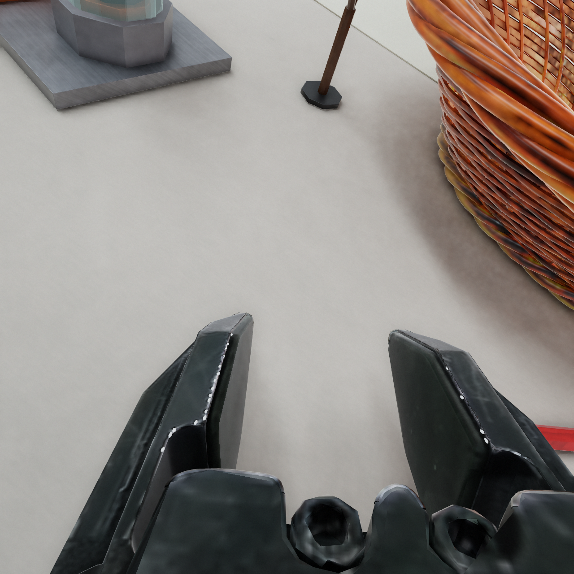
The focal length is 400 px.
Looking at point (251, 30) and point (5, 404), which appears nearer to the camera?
point (5, 404)

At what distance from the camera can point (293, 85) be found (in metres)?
0.243

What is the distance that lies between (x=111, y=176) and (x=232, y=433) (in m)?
0.134

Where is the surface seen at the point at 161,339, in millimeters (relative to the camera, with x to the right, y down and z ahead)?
(-42, 17, 134)

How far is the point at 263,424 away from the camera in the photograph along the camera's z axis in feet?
0.415

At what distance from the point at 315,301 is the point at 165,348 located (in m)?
0.060

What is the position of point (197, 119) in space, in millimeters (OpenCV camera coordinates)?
(-45, -85, 203)

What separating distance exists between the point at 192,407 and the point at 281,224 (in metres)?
0.125

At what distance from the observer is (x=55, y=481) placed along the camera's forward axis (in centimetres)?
10.5

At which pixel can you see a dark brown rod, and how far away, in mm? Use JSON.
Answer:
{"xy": [315, 95], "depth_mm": 236}

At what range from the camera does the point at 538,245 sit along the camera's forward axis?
17.8cm

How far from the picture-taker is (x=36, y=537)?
98mm

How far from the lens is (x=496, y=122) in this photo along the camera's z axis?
0.414 feet

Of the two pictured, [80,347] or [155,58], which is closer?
[80,347]

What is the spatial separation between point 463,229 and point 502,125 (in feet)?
0.287

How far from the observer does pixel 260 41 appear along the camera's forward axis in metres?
0.263

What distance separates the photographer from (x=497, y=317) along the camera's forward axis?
17.7 centimetres

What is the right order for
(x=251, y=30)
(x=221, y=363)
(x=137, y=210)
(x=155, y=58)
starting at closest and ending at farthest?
1. (x=221, y=363)
2. (x=137, y=210)
3. (x=155, y=58)
4. (x=251, y=30)
